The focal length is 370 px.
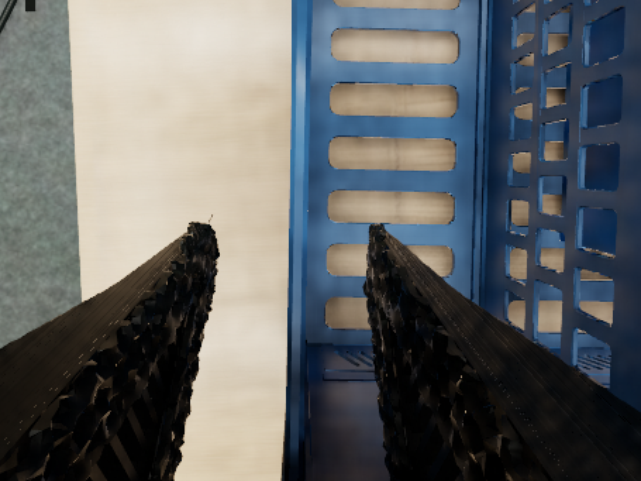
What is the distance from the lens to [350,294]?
17.3 cm

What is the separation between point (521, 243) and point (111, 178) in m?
0.172

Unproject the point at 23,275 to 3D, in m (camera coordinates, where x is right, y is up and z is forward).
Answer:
(-0.598, -0.062, 0.740)

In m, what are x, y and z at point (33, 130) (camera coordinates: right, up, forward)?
(-0.574, 0.223, 0.687)

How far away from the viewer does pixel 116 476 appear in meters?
0.068

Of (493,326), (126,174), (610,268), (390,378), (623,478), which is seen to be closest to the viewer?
(623,478)

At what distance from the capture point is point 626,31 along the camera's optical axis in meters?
0.091

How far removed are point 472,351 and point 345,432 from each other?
8.0cm

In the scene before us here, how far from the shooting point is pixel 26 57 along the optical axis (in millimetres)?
659

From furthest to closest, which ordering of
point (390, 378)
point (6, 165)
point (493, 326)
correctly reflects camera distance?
point (6, 165) > point (390, 378) > point (493, 326)

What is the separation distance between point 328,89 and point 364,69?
0.018 metres

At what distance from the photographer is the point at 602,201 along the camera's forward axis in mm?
104

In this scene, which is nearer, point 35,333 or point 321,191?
point 35,333

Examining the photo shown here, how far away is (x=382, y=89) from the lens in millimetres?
163

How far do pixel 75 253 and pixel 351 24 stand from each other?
0.784 m

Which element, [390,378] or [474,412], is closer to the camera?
[474,412]

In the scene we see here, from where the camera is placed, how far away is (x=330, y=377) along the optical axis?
0.149 meters

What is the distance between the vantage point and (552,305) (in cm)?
18.7

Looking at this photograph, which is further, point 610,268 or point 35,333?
point 610,268

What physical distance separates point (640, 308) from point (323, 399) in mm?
92

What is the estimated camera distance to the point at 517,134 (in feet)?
0.541

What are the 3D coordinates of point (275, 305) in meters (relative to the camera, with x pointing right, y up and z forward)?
(-0.022, -0.027, 0.179)

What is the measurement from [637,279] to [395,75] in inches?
4.35
